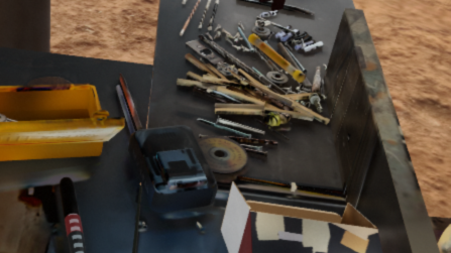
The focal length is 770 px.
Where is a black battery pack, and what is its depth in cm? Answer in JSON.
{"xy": [165, 154], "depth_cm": 92.5}
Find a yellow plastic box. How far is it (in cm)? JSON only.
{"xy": [62, 135], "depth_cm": 87.9}
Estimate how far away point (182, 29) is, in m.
1.236
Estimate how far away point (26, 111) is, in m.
1.029
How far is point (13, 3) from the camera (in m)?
1.688
